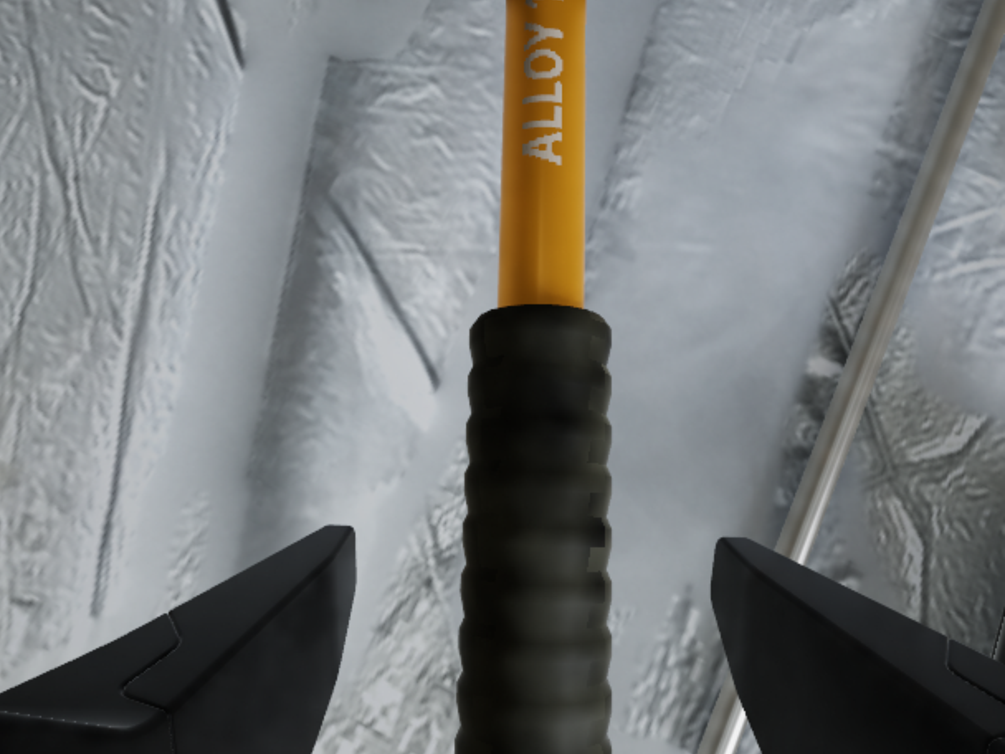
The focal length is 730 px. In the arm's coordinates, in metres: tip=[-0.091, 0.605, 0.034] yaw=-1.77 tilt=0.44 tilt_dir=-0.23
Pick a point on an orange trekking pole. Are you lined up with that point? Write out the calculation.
Orange trekking pole: at (511, 617)
Spot straight below the gripper: (528, 560)
Offset right in the picture ≈ -0.002 m
Offset up in the picture ≈ -0.010 m
Picture right, in the arm's axes = (cos(yaw), sin(yaw)) = (cos(-1.77), sin(-1.77)) = (-0.198, -0.980)
Picture up, in the arm's axes = (-sin(yaw), cos(yaw)) = (0.980, -0.198)
Move = offset right × picture right + offset up × picture up = -0.002 × (-0.198, -0.980) + (-0.010) × (0.980, -0.198) = (-0.009, 0.004) m
New position = tip + move = (-0.091, 0.605) + (-0.009, 0.004) = (-0.100, 0.609) m
Distance to move = √((-0.009)² + 0.004²) = 0.010 m
Lined up (within 0.02 m)? 0.010 < 0.02, so yes
